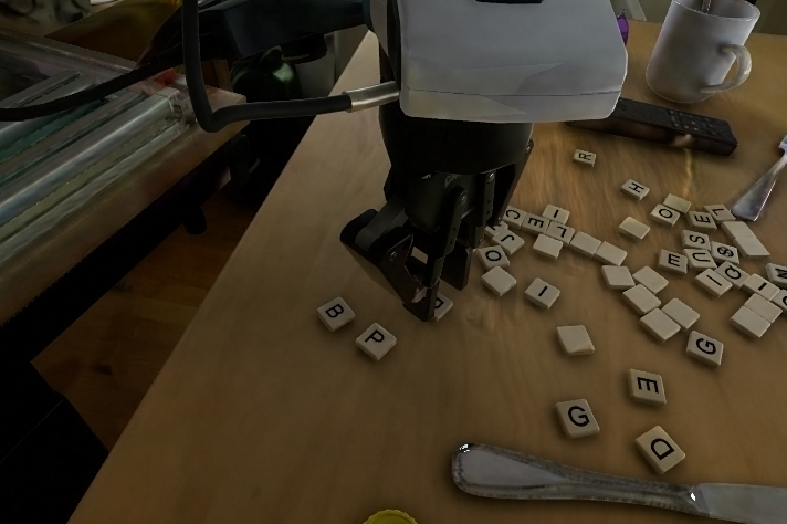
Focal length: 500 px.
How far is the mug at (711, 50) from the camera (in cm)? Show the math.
Actual size ~ 9.7 cm
Edges: (657, 37), (751, 61)
Apparent size = sqrt((751 - 657)**2 + (61 - 37)**2) = 97 px
Depth = focal length * actual size / apparent size = 500 * 9.7 / 97 = 50.0 cm
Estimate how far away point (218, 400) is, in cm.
28.1
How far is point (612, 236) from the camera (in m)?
0.396
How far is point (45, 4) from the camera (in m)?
1.376
